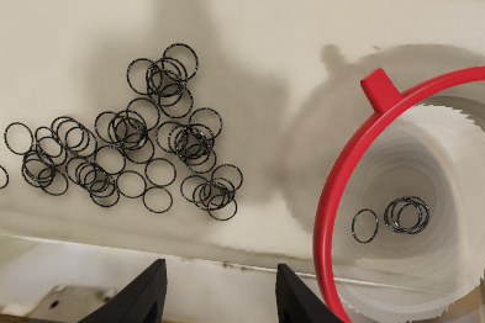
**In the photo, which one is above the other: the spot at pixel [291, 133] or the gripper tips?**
The spot at pixel [291, 133].

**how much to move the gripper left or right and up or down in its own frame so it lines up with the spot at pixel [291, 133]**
3.7 cm right, then 3.9 cm up.

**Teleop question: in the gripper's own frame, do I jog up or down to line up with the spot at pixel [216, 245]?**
Down.

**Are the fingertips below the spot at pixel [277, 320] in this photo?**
No.

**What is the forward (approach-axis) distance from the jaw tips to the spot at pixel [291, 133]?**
6.5 cm.

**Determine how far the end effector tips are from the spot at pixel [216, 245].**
7.4 cm.

